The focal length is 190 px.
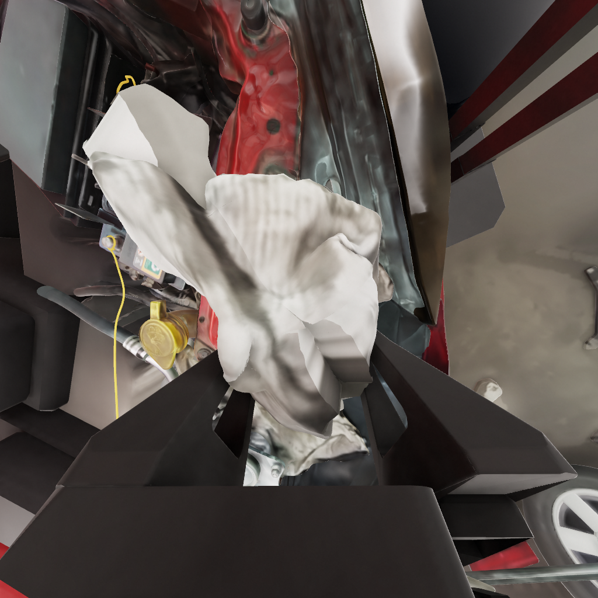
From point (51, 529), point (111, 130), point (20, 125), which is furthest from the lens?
point (20, 125)

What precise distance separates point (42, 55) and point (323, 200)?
1.427 ft

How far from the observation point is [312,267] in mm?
64

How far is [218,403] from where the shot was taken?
0.060 meters

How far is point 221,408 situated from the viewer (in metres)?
0.259

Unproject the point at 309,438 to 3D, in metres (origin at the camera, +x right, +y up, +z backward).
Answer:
(0.014, -0.195, -0.267)

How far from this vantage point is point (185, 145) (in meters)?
0.063

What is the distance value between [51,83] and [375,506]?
47.2cm

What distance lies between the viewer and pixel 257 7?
170 millimetres

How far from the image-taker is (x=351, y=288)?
62 millimetres

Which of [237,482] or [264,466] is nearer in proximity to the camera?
[237,482]

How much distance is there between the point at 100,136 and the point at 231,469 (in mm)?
121

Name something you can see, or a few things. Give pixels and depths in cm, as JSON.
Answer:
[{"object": "yellow washer cap", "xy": [168, 360], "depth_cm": 25.4}, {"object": "hose", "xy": [86, 312], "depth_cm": 38.0}, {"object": "black box", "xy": [104, 52], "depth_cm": 24.8}, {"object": "white dirty rag", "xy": [274, 254], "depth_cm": 6.7}, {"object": "long curved grey tube", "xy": [105, 291], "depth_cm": 34.6}]

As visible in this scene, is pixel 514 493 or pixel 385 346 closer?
pixel 514 493

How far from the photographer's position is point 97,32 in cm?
23.9

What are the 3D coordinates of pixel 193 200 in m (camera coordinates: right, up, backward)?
(-0.037, 0.035, -0.068)

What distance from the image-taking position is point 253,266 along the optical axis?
2.60 inches

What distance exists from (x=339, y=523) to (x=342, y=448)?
288mm
